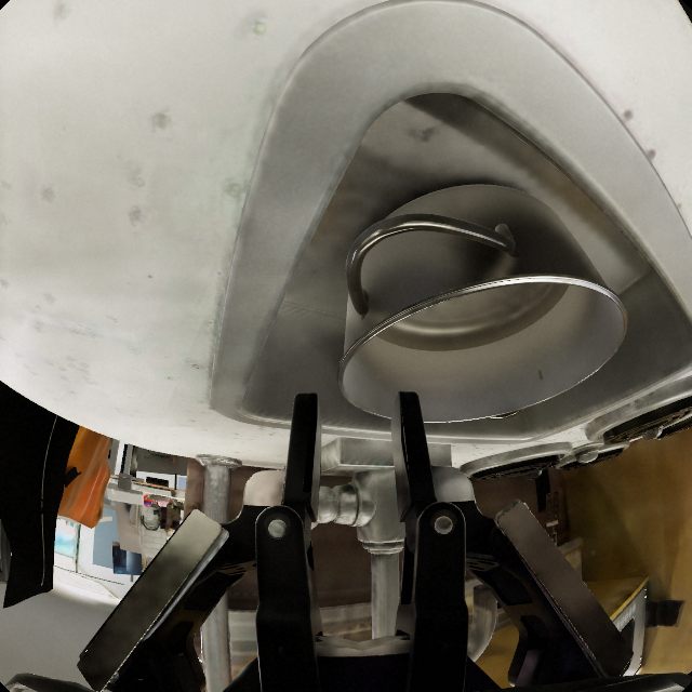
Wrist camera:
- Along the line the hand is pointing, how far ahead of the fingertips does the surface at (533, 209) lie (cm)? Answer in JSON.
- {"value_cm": 4.5}
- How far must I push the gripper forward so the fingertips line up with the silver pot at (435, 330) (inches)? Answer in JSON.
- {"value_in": 3.6}
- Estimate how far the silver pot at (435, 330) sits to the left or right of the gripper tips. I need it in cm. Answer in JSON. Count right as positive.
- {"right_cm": 5.4}
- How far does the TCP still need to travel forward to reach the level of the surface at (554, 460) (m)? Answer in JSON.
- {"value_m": 0.051}
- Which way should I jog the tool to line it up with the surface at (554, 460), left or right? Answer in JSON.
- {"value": "right"}
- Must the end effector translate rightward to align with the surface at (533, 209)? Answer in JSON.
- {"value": true}
